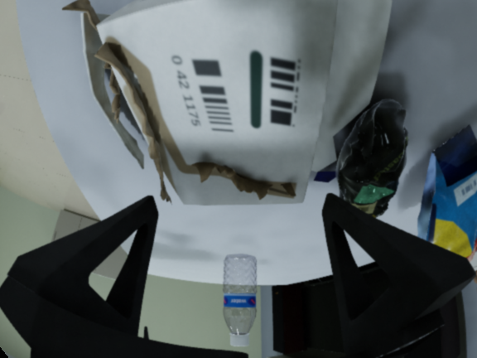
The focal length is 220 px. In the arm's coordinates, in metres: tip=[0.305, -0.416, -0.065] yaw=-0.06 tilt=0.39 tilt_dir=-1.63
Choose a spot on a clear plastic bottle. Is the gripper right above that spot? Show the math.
Clear plastic bottle: at (244, 265)
Spot straight below the gripper: (238, 199)
Gap right in the image ≈ 0.004 m
Gap up in the image ≈ -0.275 m
Image right, in the arm's axes = (cos(yaw), sin(yaw)) = (cos(-0.06), sin(-0.06)) = (0.998, -0.060)
Image up, in the arm's axes = (-sin(yaw), cos(yaw)) = (0.060, 0.998)
Move = gap right * image right + gap up * image up = 0.004 * (0.998, -0.060) + (-0.275) * (0.060, 0.998) = (-0.013, -0.275) m
Goal = tip + move = (0.305, -0.416) + (-0.013, -0.275) = (0.292, -0.691) m
Distance to move = sqrt((-0.013)^2 + (-0.275)^2) = 0.275 m
Lined up (within 0.02 m)? 0.275 >= 0.02, so no
